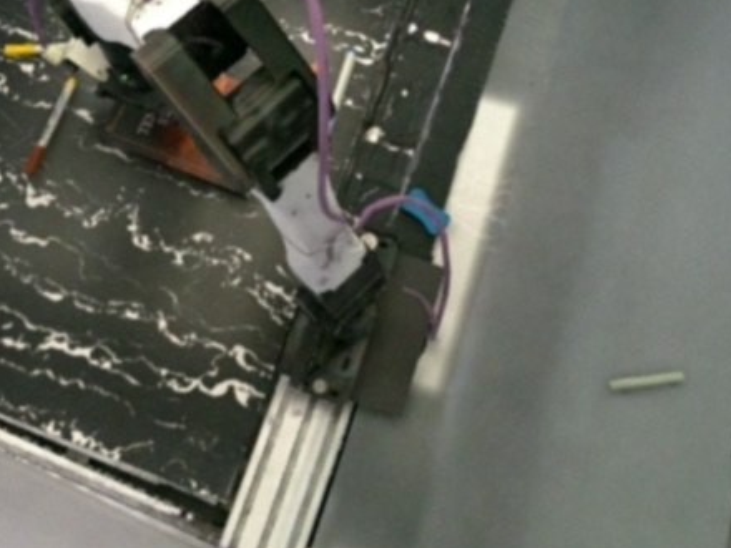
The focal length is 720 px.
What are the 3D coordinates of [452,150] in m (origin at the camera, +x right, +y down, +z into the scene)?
(0.108, -0.157, 0.905)

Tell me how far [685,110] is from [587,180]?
160mm

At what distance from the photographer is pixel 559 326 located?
2.850 ft

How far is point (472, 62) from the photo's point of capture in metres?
0.931

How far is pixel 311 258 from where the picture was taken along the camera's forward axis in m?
0.632

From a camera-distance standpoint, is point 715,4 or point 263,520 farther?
point 715,4

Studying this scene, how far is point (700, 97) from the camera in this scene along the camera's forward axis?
93.8 centimetres

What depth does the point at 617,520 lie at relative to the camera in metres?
0.831

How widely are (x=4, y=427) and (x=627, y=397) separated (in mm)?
733

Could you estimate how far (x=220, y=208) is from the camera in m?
0.872

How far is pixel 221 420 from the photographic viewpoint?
0.823 metres

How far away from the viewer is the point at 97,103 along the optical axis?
0.890 meters

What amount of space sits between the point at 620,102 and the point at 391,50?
297 millimetres

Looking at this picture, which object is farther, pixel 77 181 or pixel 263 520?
pixel 77 181

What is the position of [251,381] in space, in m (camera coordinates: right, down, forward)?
(-0.133, 0.122, 0.834)

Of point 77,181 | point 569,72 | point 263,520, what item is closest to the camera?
point 263,520

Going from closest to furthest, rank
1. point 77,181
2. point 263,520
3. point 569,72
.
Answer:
point 263,520 → point 77,181 → point 569,72

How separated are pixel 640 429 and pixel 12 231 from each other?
77.1 cm

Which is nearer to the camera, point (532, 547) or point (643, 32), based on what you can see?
point (532, 547)

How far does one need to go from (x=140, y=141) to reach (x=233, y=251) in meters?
0.182

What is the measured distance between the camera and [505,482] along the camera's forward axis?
0.831m

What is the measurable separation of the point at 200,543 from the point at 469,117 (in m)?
0.603

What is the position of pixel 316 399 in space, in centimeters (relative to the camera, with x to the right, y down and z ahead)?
(-5.9, 14.3, 84.7)
